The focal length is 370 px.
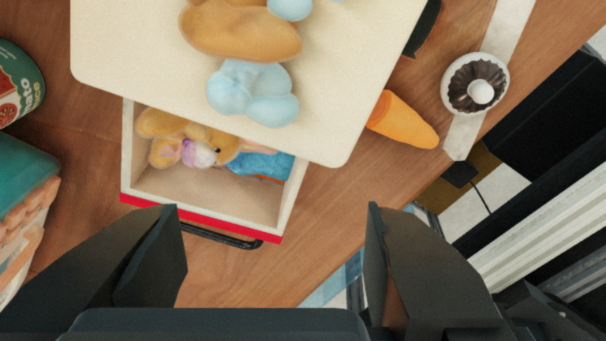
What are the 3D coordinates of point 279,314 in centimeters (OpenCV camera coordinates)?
(-0.2, 1.3, 3.5)

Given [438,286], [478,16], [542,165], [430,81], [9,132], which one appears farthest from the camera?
[542,165]

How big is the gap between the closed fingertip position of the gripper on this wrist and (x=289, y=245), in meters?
0.285

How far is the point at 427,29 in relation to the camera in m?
0.262

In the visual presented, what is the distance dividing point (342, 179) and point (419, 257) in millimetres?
263

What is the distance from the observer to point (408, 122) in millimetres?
274

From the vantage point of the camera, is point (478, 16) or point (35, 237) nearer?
point (478, 16)

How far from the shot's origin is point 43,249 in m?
0.412

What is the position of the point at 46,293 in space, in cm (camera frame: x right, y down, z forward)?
(-4.4, 2.1, 6.4)

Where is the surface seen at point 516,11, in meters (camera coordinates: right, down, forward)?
(0.144, -0.107, 0.252)

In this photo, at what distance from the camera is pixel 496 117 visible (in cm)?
29.4

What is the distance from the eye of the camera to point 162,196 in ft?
0.820

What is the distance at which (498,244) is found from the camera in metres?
0.347

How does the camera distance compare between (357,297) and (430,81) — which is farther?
(357,297)

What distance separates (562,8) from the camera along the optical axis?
0.249 metres

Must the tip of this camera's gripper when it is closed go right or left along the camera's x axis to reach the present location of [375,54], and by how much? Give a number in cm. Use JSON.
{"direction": "right", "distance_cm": 4.1}

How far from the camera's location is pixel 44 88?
11.94 inches

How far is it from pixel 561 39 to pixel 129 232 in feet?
0.982

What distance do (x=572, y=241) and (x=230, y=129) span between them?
1.017 feet

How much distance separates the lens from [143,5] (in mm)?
168

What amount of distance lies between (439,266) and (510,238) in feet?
1.057

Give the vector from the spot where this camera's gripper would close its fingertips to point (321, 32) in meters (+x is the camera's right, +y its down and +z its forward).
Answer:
(0.016, -0.079, 0.062)

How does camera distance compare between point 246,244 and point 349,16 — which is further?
point 246,244

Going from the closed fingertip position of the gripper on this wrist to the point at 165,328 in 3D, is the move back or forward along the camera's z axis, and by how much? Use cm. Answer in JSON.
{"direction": "back", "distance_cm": 7.4}

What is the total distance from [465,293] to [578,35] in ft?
0.910

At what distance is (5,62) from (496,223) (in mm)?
436

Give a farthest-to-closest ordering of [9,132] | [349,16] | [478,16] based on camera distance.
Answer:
[9,132] → [478,16] → [349,16]
